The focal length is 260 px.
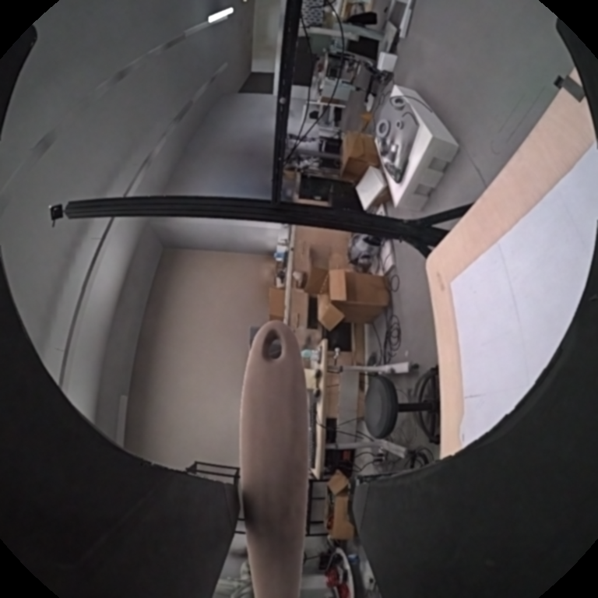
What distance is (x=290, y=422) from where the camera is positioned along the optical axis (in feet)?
0.252

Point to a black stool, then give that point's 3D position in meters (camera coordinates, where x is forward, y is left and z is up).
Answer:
(376, 411), at (1.083, -0.350, -0.508)

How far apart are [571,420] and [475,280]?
0.411m

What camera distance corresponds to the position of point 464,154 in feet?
3.672

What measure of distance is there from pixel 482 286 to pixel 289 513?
1.262 ft

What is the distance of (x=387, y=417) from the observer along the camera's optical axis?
0.986 metres

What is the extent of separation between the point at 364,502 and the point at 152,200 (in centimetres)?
138.0

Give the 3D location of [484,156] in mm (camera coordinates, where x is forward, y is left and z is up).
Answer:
(958, -931, 712)

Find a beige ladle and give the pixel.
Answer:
(280, 522)

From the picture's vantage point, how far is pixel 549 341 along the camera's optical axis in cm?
19.3

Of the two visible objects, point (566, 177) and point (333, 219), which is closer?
point (566, 177)

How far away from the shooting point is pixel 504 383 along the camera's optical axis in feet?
0.830

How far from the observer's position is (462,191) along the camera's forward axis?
1173mm

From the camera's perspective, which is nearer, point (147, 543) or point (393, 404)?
point (147, 543)

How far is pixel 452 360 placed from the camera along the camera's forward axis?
1.330 feet

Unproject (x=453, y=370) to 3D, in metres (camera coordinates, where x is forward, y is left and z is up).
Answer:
(0.396, -0.270, -0.125)

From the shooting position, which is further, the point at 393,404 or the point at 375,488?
the point at 393,404

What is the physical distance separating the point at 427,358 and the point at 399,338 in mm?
419

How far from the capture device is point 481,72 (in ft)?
2.633
